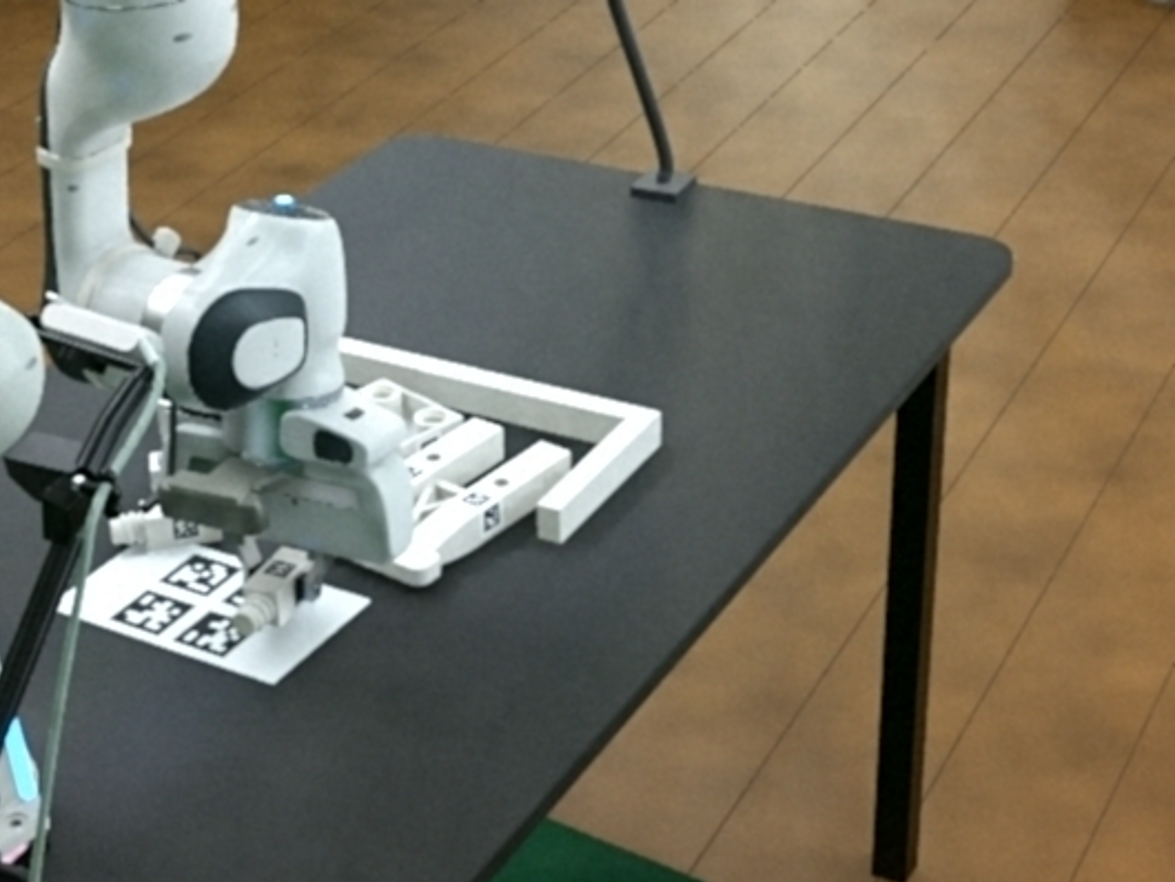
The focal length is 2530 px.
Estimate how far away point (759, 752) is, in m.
2.970
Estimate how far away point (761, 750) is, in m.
2.974
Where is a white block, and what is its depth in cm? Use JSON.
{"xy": [289, 563], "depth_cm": 188.4}
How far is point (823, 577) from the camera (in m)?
3.300
